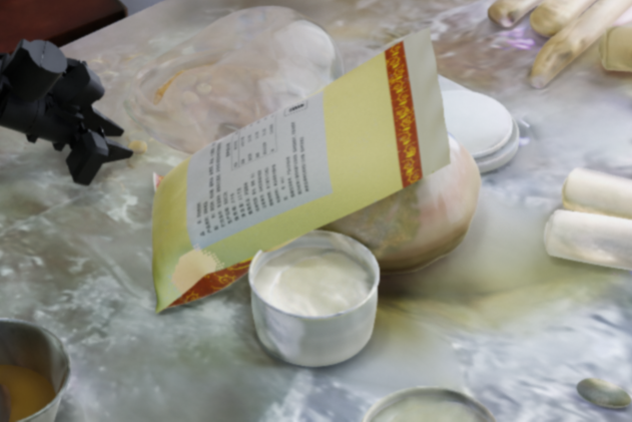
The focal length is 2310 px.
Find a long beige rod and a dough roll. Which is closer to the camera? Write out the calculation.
Long beige rod: pixel (612, 8), depth ~ 326.1 cm
Dough roll: pixel (586, 244), depth ~ 285.5 cm
Comparison: 285.5 < 326.1
Closer: dough roll
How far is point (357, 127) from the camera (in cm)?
283.9
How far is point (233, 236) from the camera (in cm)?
281.5
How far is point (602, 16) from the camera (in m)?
3.25
